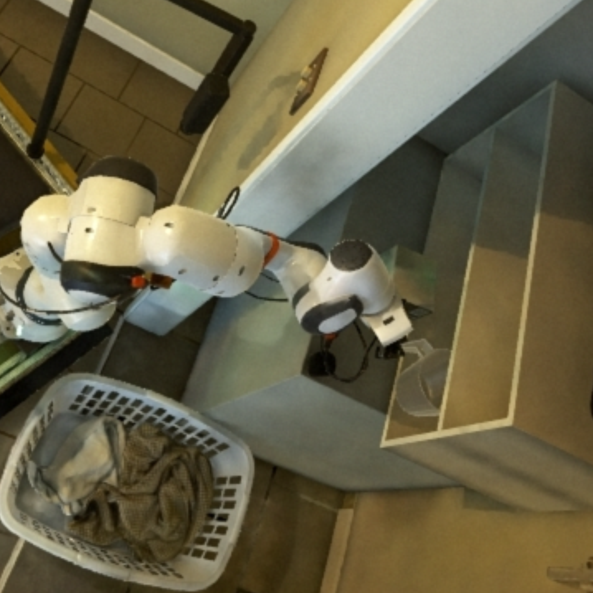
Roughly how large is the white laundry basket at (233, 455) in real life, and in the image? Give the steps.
Real span ≈ 60.2 cm
Opposite edges: (13, 444), (242, 520)
Apparent span = √((242 − 13)² + (520 − 444)²) = 241 px
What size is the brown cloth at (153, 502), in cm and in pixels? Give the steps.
Real span ≈ 24.7 cm
Opposite edges: (120, 480), (196, 532)
Apparent span = √((196 − 120)² + (532 − 480)²) = 92 px
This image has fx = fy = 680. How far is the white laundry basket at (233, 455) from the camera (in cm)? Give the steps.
Distance = focal length × real span ÷ apparent span = 680 × 60.2 ÷ 241 = 169.9 cm
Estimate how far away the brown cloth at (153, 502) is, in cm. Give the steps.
Distance = focal length × real span ÷ apparent span = 680 × 24.7 ÷ 92 = 182.6 cm
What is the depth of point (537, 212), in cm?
127.6
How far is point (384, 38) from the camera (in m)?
0.913
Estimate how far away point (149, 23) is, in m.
2.250
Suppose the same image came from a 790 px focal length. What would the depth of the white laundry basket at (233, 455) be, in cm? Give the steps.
Distance = focal length × real span ÷ apparent span = 790 × 60.2 ÷ 241 = 197.3 cm
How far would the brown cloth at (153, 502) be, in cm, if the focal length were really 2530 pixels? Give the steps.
Distance = focal length × real span ÷ apparent span = 2530 × 24.7 ÷ 92 = 679.2 cm
